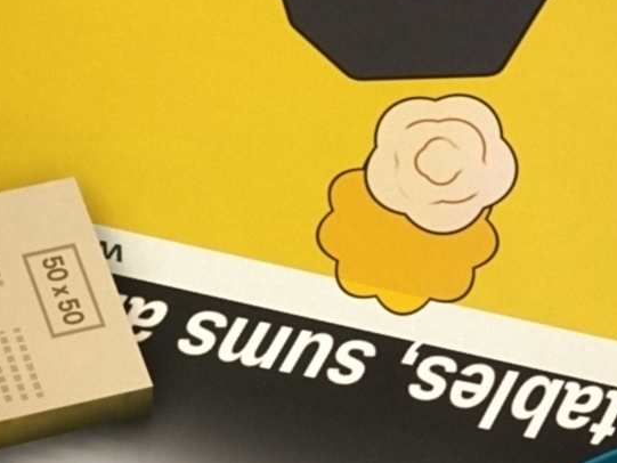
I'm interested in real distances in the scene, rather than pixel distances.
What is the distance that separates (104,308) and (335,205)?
0.191ft

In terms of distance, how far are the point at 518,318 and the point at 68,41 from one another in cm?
11.2

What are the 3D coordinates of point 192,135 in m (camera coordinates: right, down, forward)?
(-0.024, -0.020, 0.749)

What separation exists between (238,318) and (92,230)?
3.4 cm

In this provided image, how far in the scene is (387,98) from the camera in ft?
2.487

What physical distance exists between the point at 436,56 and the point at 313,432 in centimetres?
9.7

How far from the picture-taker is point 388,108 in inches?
29.78

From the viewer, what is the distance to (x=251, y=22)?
0.767 meters

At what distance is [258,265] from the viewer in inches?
28.80

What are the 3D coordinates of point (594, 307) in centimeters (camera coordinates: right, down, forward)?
(5.7, 1.5, 73.1)

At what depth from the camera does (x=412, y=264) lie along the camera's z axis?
28.90 inches

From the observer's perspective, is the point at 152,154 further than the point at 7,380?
Yes

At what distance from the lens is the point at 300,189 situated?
29.25 inches

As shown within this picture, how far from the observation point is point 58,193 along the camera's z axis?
722 mm

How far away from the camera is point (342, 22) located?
0.769 meters
